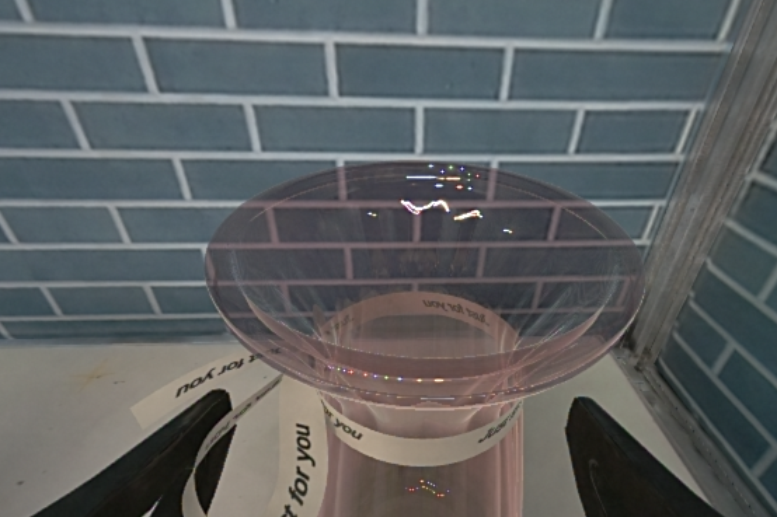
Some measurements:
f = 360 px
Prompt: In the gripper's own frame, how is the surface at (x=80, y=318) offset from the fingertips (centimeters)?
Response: Shift 32.9 cm left, 14.6 cm down and 20.5 cm forward.

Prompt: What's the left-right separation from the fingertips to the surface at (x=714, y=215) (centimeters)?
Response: 24.7 cm right, roughly.

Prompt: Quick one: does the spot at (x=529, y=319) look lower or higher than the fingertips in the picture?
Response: The spot at (x=529, y=319) is higher in the picture.

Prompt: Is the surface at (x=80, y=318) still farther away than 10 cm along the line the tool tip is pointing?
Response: Yes

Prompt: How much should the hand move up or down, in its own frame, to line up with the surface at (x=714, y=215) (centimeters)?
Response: Go 3.4 cm down.

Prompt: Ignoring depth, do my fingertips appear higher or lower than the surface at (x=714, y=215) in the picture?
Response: In the picture, the fingertips appear lower than the surface at (x=714, y=215).

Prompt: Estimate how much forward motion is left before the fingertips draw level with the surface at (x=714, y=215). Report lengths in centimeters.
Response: 21.4 cm or so.

